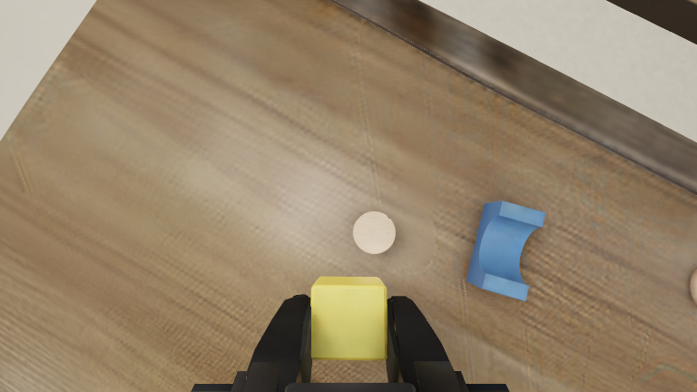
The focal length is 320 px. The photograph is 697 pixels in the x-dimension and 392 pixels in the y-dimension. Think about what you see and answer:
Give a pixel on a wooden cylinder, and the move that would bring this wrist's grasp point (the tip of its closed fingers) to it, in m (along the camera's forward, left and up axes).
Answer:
(369, 234), offset (0.074, -0.014, 0.027)

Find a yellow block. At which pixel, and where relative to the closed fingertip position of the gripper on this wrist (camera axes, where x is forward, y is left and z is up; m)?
[361,306], offset (-0.013, -0.005, 0.009)

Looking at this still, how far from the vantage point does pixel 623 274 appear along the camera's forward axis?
243 mm

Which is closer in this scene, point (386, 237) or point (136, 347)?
point (386, 237)

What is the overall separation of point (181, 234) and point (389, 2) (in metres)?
0.245

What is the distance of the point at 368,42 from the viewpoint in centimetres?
26.1

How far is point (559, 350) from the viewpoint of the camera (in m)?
0.238

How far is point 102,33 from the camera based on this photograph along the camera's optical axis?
10.34 inches

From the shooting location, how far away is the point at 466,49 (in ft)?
0.840

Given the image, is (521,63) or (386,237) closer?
(386,237)

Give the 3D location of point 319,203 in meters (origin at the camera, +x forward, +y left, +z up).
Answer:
(0.249, 0.023, -0.006)

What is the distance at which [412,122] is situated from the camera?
0.254 m

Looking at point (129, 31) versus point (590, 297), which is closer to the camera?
point (590, 297)

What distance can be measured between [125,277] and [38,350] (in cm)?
8.1

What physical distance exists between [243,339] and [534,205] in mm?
241

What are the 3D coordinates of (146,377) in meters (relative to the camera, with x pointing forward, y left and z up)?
(0.238, 0.148, -0.134)

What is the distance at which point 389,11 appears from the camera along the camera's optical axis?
0.259 metres

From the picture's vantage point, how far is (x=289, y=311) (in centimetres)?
12.5

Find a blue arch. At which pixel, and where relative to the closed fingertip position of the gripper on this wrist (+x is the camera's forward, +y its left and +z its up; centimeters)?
[485,264], offset (8.5, -9.6, 0.4)

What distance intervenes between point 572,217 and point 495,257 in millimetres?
72
